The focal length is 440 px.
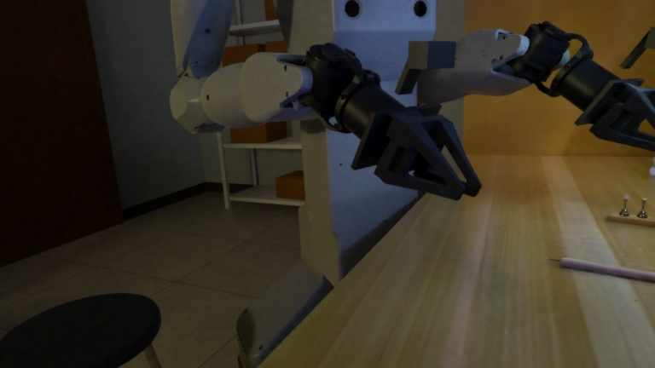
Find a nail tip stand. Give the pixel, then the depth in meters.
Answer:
[634, 220], 0.545 meters

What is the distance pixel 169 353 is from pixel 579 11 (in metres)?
1.64

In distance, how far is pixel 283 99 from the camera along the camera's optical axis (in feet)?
1.71

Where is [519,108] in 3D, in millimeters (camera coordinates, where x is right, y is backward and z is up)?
(446, -1014, 175)

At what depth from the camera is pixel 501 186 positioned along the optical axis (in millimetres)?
765

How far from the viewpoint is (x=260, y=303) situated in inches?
44.98

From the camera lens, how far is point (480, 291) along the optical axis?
0.41m

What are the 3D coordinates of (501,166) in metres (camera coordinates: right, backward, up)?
(0.369, -0.927, 0.037)

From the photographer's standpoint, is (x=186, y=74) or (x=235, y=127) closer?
(x=235, y=127)

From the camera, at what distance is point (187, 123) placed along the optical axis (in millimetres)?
833

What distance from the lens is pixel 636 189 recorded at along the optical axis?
0.70 meters

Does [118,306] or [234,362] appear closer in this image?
[118,306]

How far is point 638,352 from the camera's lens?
0.31m

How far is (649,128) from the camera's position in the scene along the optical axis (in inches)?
36.33

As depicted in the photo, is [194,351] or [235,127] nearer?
[235,127]

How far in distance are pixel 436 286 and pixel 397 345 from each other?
10.5cm

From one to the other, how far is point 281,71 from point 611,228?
44.7 centimetres

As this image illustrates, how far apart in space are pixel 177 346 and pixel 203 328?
0.438 ft
